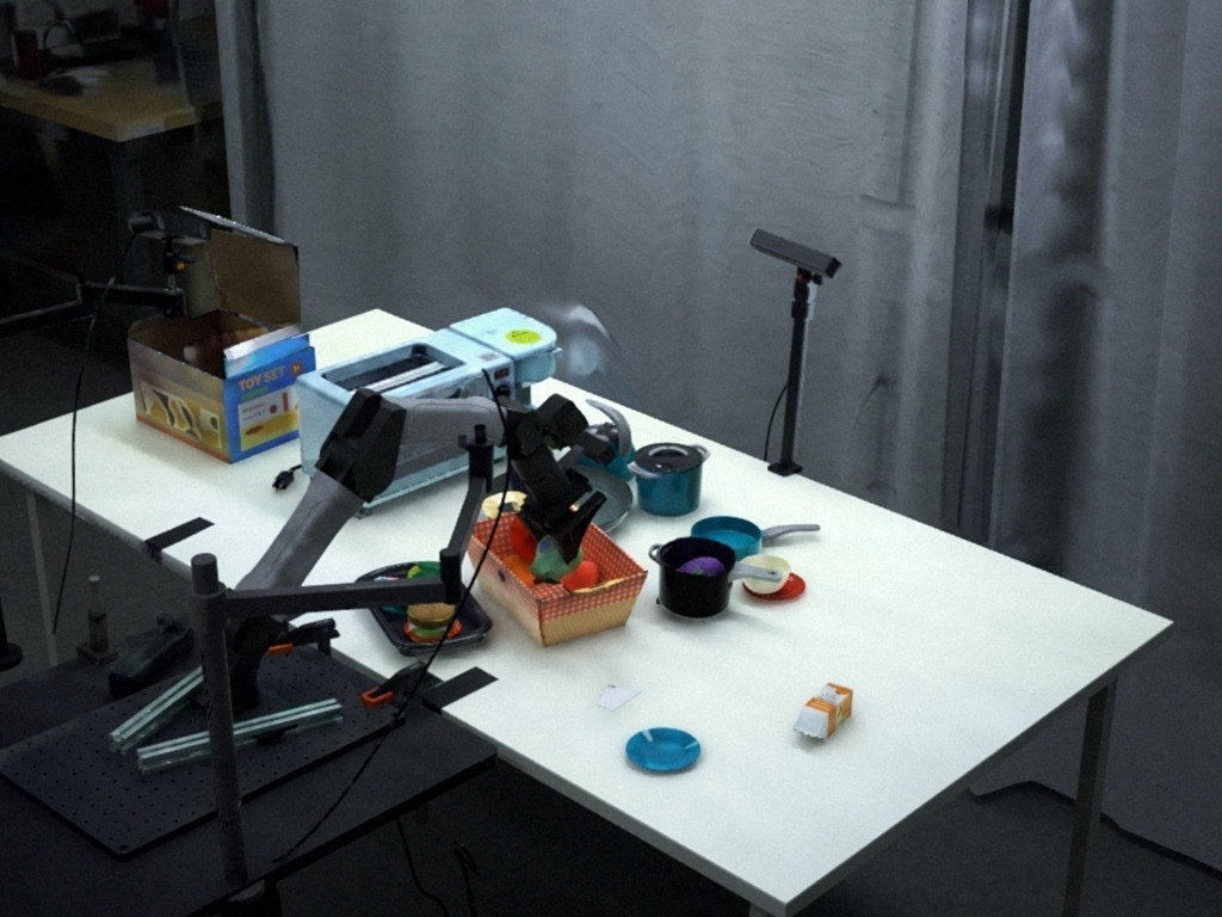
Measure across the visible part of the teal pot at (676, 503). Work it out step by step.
Actual size ≈ 11.4 cm
Opposite edges: (636, 493), (702, 475)
Size in the image = √((702 − 636)² + (493 − 475)²) = 68 px
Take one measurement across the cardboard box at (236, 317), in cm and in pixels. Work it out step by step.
Actual size ≈ 39.3 cm
Opposite edges: (190, 445), (267, 235)
Size in the image = √((267 − 190)² + (445 − 235)²) = 224 px
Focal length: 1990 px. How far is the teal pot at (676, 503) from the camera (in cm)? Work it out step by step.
Distance = focal length × actual size / size in the image = 1990 × 11.4 / 68 = 333.6 cm
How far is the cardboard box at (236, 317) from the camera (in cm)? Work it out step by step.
Distance = focal length × actual size / size in the image = 1990 × 39.3 / 224 = 349.1 cm
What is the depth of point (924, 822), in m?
3.807
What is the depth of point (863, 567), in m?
3.101
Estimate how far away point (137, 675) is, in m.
2.696
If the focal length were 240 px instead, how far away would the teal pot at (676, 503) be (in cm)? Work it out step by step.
Distance = focal length × actual size / size in the image = 240 × 11.4 / 68 = 40.2 cm
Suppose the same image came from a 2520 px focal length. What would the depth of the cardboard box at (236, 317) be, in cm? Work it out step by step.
Distance = focal length × actual size / size in the image = 2520 × 39.3 / 224 = 442.1 cm
